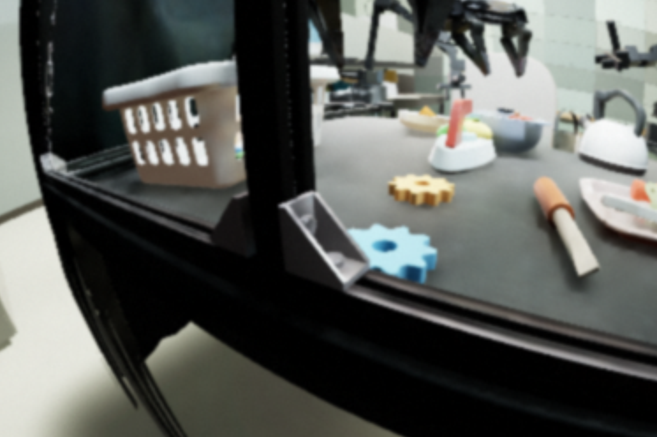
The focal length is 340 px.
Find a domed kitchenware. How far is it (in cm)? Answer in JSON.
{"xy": [605, 150], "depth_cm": 38.3}
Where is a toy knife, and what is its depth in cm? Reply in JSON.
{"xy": [543, 192], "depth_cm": 23.2}
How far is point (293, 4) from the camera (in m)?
0.104
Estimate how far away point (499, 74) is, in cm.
118.5
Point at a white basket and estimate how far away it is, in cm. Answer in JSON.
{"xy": [221, 113], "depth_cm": 27.1}
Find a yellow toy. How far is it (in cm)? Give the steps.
Position in the image: (406, 189)
Opposite edges: (389, 187), (454, 192)
Apparent size = √((454 − 389)² + (192 − 187)²) = 65 px
Physical size ≈ 5.2 cm
Distance = focal length × physical size ÷ apparent size = 340 × 5.2 ÷ 65 = 27.2 cm
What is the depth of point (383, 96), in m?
1.067
